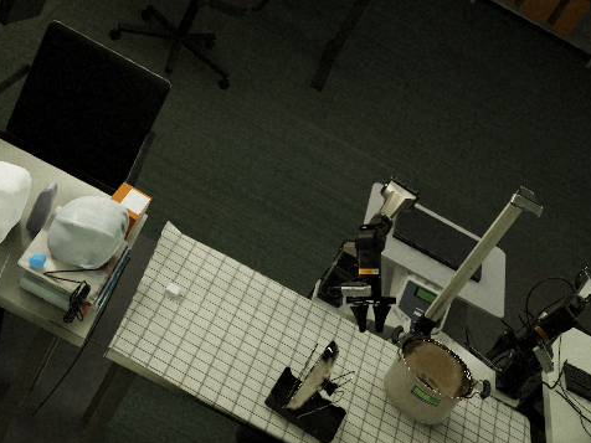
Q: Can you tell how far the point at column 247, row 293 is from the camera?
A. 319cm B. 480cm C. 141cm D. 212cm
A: A
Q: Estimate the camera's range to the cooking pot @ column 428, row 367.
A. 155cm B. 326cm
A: B
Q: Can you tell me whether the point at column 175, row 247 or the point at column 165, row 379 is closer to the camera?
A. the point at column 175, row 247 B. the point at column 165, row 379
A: B
